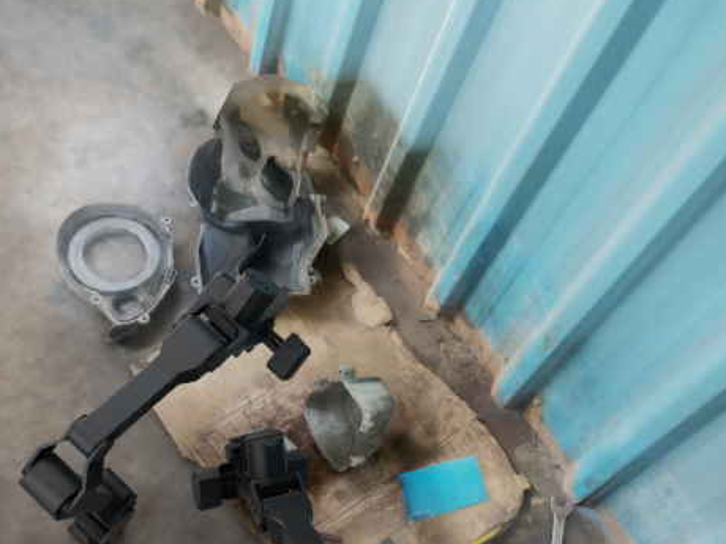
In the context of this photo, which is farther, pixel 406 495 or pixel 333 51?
pixel 333 51

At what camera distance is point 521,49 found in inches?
57.79

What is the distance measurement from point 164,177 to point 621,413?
38.91 inches

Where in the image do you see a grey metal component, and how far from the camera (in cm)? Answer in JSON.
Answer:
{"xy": [362, 407], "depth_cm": 161.9}

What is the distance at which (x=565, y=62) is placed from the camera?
4.528 feet

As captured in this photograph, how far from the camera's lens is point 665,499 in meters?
1.617

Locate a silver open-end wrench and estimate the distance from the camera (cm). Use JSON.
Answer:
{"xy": [564, 511], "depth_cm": 177.7}

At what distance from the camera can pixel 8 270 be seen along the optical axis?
1.783 m

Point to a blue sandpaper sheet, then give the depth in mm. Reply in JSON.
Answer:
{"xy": [433, 486], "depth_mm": 1738}

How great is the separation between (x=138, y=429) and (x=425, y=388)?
20.84 inches

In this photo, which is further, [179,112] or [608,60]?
[179,112]

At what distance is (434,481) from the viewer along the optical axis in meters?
1.741

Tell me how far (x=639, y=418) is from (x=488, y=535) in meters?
0.352

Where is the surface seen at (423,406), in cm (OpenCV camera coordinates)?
(11.4, 25.0, 182.7)

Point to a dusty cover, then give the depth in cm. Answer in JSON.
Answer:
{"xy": [291, 125], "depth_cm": 196.5}

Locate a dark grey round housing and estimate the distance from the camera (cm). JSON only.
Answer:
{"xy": [130, 218], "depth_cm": 189.4}

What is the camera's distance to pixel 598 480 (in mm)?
1699

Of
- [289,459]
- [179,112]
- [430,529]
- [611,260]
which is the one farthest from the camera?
[179,112]

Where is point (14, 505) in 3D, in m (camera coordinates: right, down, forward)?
(-0.554, 0.372, 1.575)

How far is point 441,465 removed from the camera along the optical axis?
1.762 metres

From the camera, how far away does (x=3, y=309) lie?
1742mm

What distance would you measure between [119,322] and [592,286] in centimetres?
81.0
